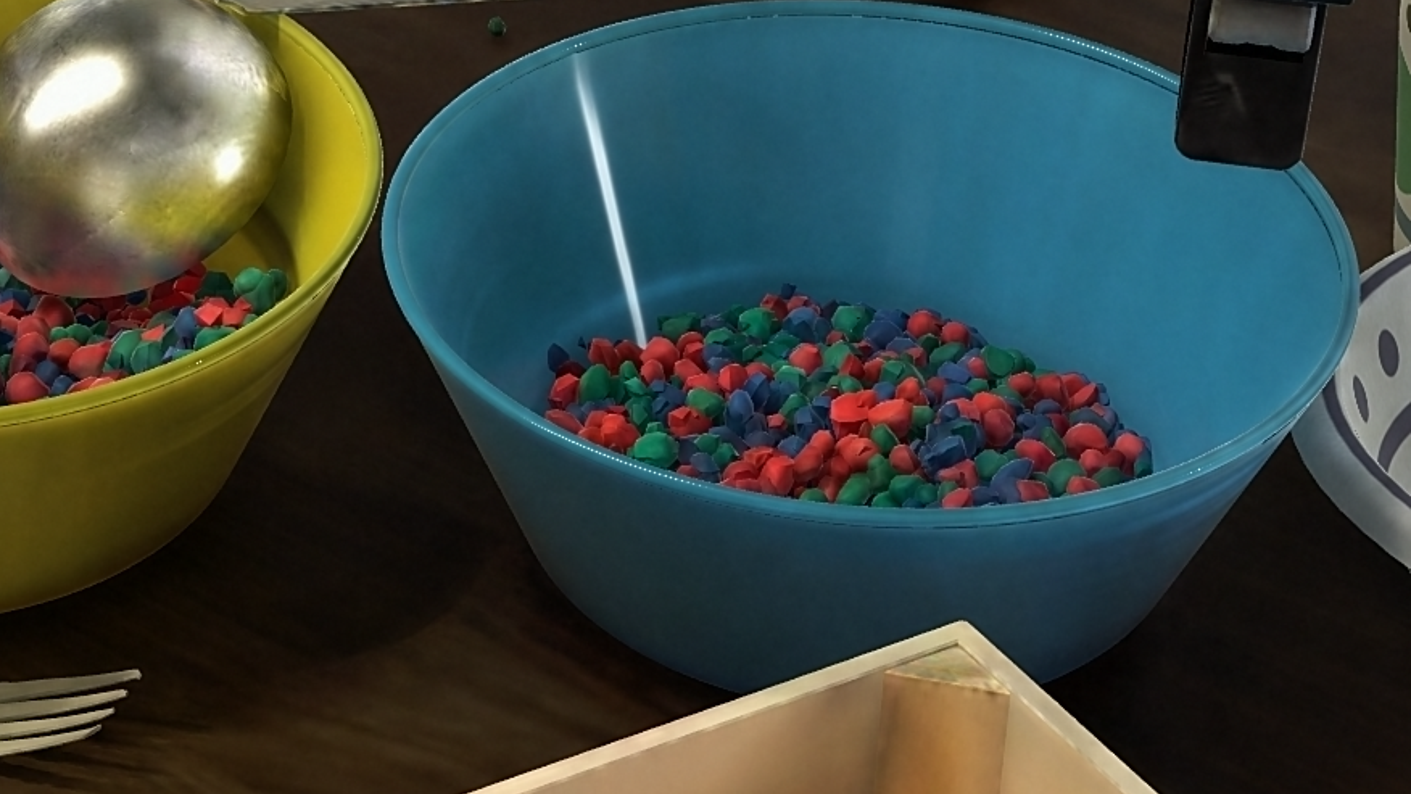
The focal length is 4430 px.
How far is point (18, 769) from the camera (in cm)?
76.9
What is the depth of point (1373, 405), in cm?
82.8
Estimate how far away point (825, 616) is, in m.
0.752
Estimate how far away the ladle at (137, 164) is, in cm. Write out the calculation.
Real size ≈ 5.7 cm
Edges: (56, 1), (190, 268)
Apparent size = √((190 − 56)² + (268 − 1)²) = 299 px
Distance from the camera = focal length × real size ÷ apparent size = 4430 × 5.7 ÷ 299 = 84.5 cm
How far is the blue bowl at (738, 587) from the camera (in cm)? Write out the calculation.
Real size ≈ 16.6 cm
Edges: (430, 358), (1354, 327)
Apparent size = √((1354 − 430)² + (358 − 327)²) = 925 px
Distance from the camera = focal length × real size ÷ apparent size = 4430 × 16.6 ÷ 925 = 79.5 cm
